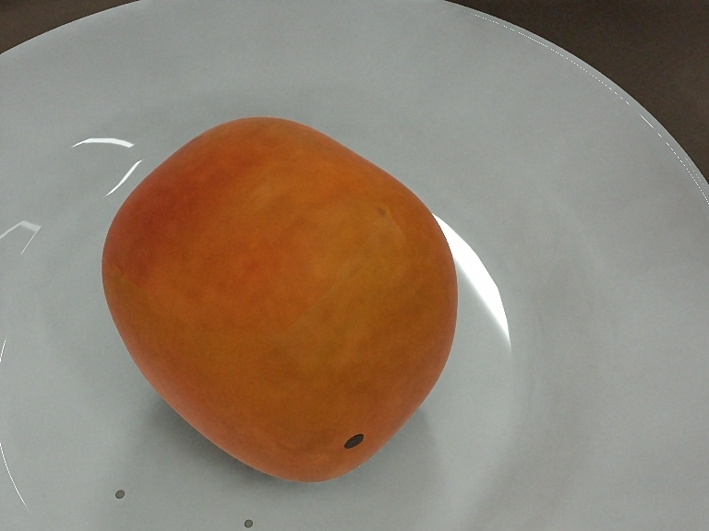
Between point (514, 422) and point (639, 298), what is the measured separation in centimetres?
4.1

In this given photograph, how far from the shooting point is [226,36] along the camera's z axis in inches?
10.88

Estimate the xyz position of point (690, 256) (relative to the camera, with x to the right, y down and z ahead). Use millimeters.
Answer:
(78, -2, 217)

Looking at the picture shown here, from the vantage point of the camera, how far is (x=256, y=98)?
274 millimetres

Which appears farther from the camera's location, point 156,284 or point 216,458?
point 216,458

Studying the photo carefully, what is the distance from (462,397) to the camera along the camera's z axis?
0.224 m

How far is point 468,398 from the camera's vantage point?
0.224m

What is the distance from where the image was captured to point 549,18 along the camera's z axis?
318 mm

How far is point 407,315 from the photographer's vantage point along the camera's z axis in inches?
6.75

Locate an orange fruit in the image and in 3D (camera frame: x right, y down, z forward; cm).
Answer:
(330, 331), at (-0.4, 1.1, 16.2)

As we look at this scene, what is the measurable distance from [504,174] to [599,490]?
0.093 metres

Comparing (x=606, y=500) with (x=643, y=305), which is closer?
(x=606, y=500)

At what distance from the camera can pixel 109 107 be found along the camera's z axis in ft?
0.877

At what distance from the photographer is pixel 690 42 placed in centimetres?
30.8

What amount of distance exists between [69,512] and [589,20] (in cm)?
22.5

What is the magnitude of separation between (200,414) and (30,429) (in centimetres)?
6.4

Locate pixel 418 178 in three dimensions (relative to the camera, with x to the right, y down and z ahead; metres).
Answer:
(0.018, -0.025, 0.265)

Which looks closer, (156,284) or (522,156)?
(156,284)
